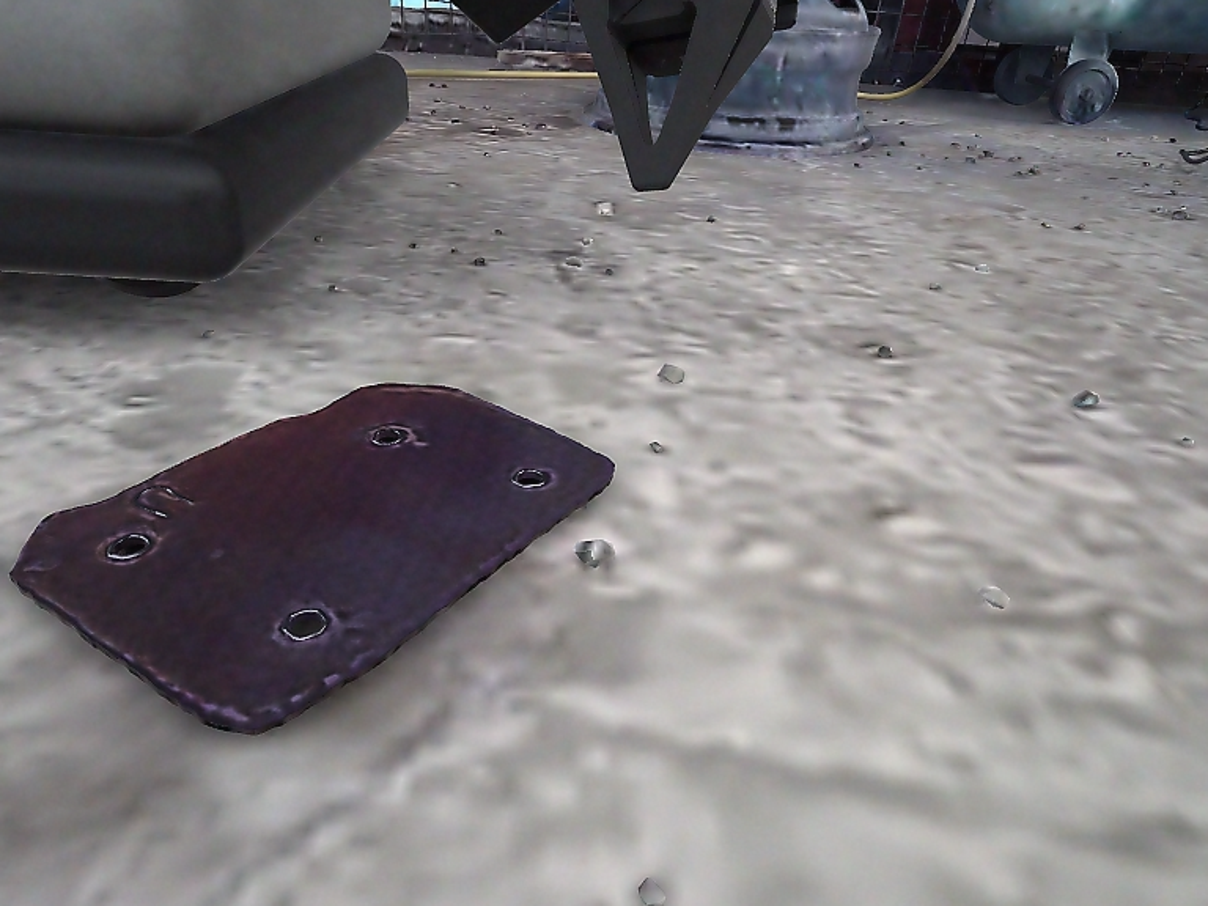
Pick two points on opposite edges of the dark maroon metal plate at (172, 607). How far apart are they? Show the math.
Real size ≈ 20.5 cm
Edge pixels: (96, 649), (583, 446)
Size in the image = sqrt((583 - 96)^2 + (649 - 446)^2) = 528 px
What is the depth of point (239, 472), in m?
0.347
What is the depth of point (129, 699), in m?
0.254
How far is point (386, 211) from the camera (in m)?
0.734
